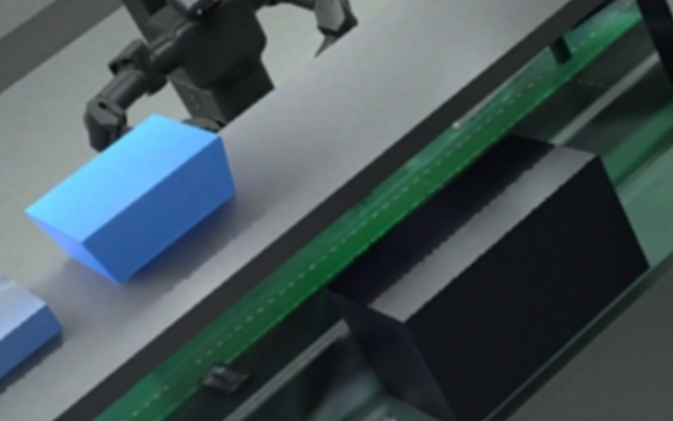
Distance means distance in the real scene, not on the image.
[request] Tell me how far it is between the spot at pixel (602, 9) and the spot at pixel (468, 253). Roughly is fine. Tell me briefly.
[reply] I get 1.6 metres.
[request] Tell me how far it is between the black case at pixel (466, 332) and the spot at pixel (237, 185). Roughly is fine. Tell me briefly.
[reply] I get 0.7 metres.
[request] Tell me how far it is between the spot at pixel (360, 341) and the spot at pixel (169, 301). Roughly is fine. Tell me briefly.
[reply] I get 0.4 metres.
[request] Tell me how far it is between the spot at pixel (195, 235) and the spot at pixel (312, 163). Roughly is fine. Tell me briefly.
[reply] I get 0.3 metres.
